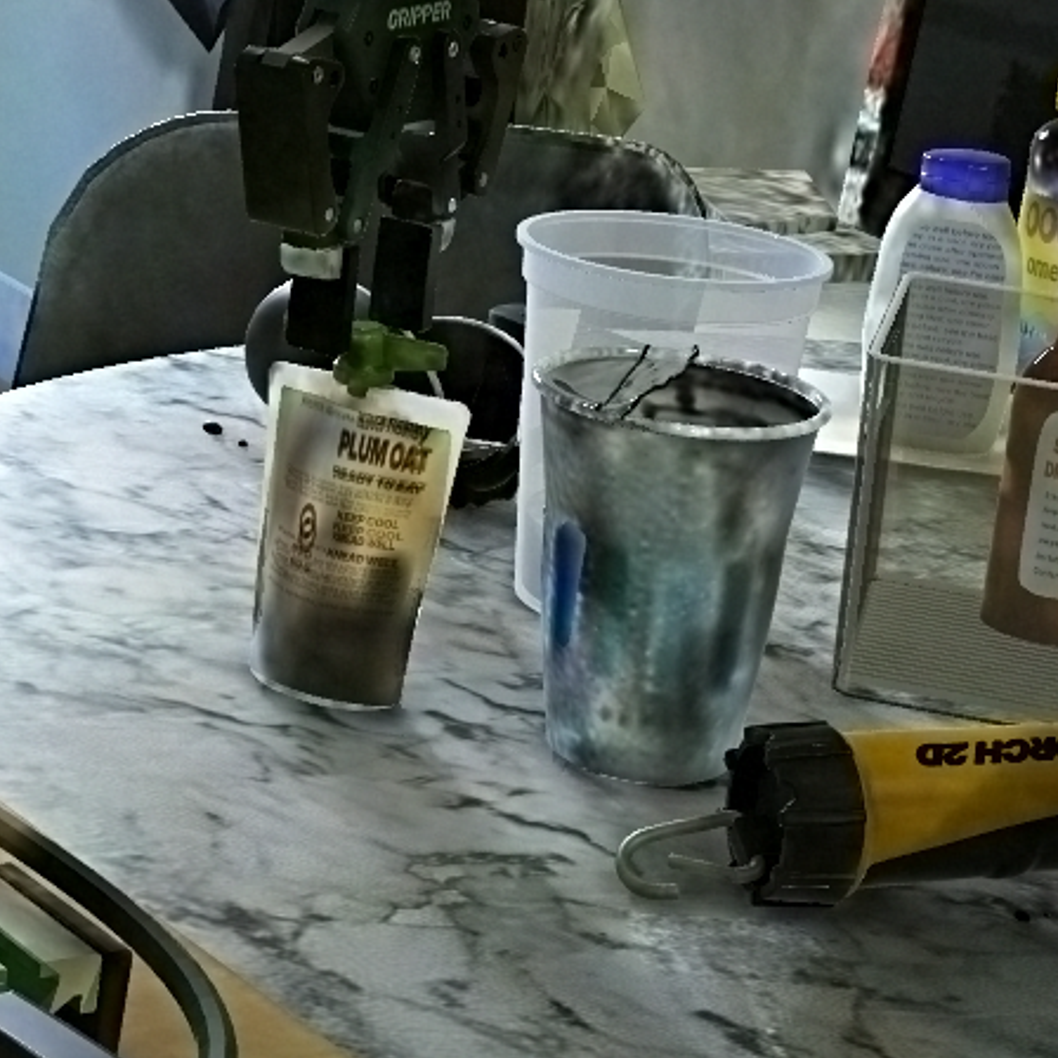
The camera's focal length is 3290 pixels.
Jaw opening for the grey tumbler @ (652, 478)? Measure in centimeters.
7.7 centimeters

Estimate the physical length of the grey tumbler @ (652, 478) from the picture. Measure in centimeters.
14.0 centimeters

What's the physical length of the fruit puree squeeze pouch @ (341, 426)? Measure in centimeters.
13.0 centimeters

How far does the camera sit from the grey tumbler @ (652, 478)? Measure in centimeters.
102.5 centimeters

